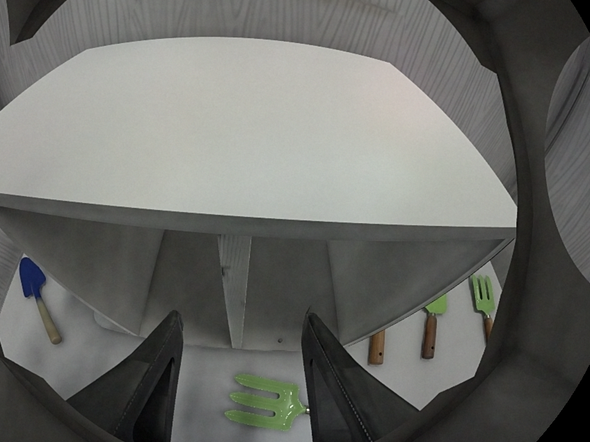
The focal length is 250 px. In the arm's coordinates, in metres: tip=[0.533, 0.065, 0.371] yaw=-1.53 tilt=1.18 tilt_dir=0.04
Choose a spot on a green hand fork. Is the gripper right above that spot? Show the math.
Green hand fork: pixel (290, 406)
Going straight down, the gripper lands at: (240, 366)
Gap right in the image: about 0.069 m
Gap up in the image: about -0.062 m
Image right, in the arm's axes = (cos(yaw), sin(yaw)) = (cos(-1.53), sin(-1.53)) = (0.041, -0.999)
Image up, in the arm's axes = (-sin(yaw), cos(yaw)) = (0.999, 0.041)
Move = gap right * image right + gap up * image up = 0.069 * (0.041, -0.999) + (-0.062) * (0.999, 0.041) = (-0.059, -0.071) m
Target = tip + move = (0.533, 0.065) + (-0.059, -0.071) = (0.474, -0.006) m
Distance to move = sqrt((-0.059)^2 + (-0.071)^2) = 0.092 m
Lined up (within 0.02 m)? 0.092 >= 0.02, so no
